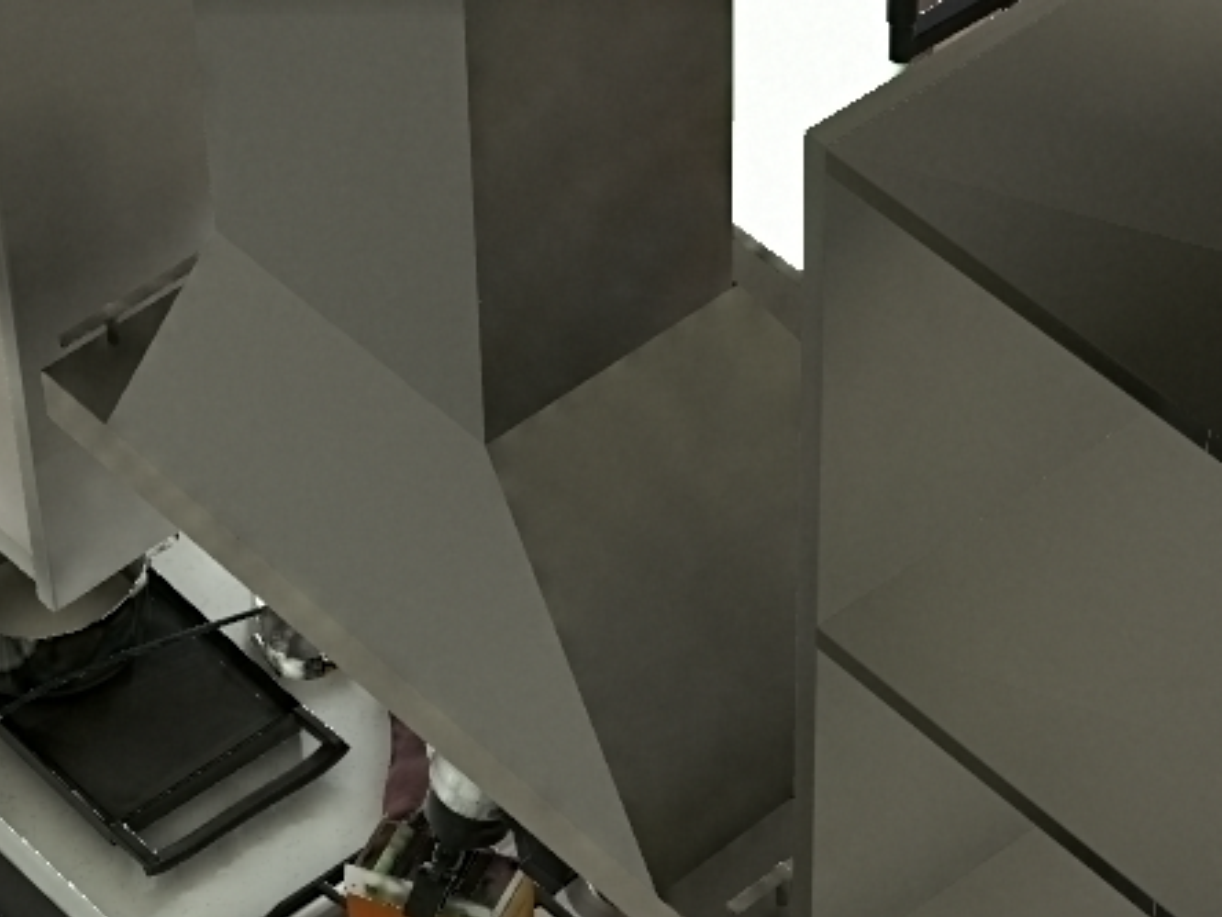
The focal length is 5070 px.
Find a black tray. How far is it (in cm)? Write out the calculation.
Pixel: (114, 761)
Edges: (69, 804), (273, 677)
Apparent size = √((273 − 69)² + (804 − 677)²) = 240 px
True size ≈ 22.7 cm
Distance from the camera = focal length × true size / apparent size = 5070 × 22.7 / 240 = 479.5 cm
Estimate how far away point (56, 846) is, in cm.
453.0
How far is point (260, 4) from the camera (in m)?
3.197
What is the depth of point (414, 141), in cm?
312.9
